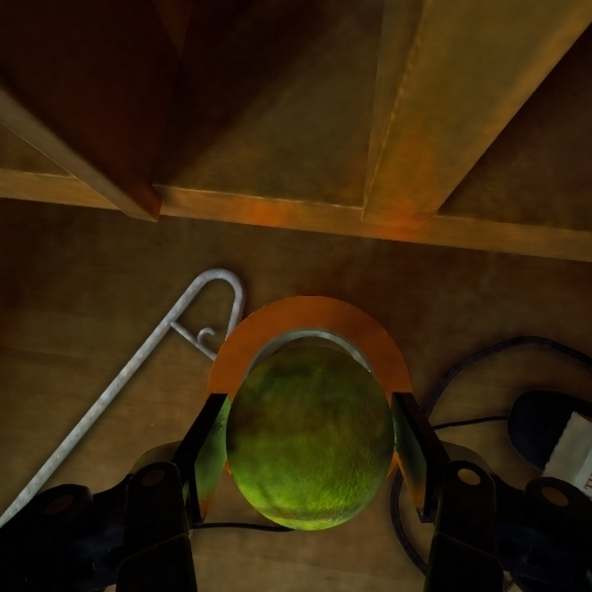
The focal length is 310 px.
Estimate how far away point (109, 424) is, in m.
0.223
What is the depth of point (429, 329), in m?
0.234
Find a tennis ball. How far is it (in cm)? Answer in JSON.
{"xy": [326, 459], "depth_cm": 8.9}
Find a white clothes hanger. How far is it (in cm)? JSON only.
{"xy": [31, 492], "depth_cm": 20.8}
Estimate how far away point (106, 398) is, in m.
0.219
